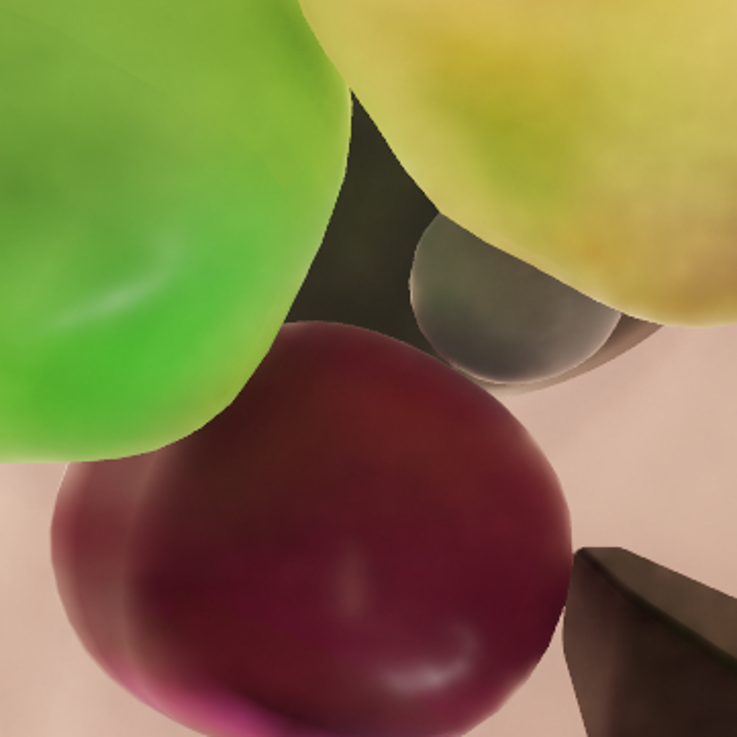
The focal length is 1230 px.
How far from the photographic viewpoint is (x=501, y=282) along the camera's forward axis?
0.102 metres

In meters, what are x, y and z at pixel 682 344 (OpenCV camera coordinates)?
(0.034, -0.003, 0.138)

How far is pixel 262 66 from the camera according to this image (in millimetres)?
77

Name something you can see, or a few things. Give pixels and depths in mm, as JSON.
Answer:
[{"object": "dark purple toy", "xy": [235, 552], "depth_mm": 93}]

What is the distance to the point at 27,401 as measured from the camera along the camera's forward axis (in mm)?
77

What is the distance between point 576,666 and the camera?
0.109m

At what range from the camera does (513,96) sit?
0.071 metres

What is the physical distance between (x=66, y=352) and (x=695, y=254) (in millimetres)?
38

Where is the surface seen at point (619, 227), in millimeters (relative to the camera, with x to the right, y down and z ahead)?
(14, -8, 74)

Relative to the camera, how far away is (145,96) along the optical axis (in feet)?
0.234

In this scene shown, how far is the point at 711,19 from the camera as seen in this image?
0.229 ft

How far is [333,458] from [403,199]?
28 mm

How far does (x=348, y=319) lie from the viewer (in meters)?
0.120
